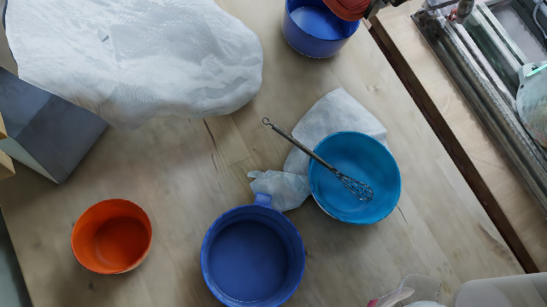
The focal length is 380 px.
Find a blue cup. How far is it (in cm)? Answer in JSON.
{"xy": [265, 271], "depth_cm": 43.1}
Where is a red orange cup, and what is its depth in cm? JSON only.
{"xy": [114, 232], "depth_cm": 41.8}
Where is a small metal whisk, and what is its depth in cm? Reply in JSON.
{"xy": [287, 137], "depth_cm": 43.1}
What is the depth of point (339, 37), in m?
0.57
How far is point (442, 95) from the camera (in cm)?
63.7
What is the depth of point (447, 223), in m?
0.50
